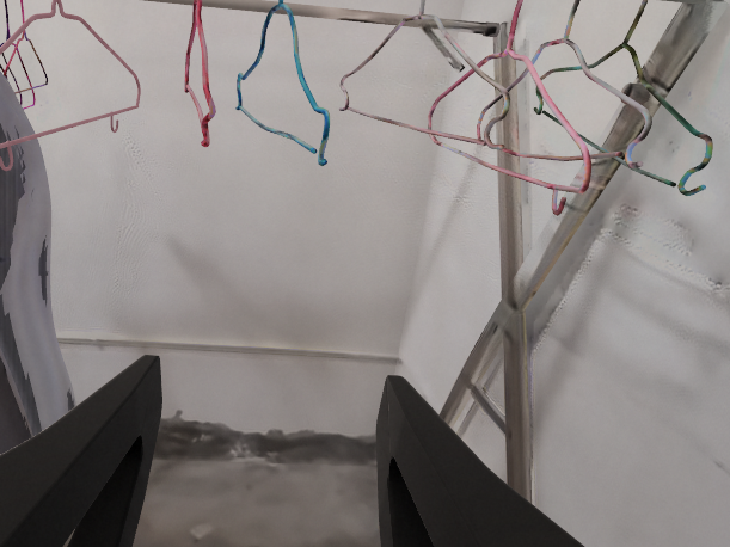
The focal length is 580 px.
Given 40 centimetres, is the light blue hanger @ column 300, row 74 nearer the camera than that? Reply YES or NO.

NO.

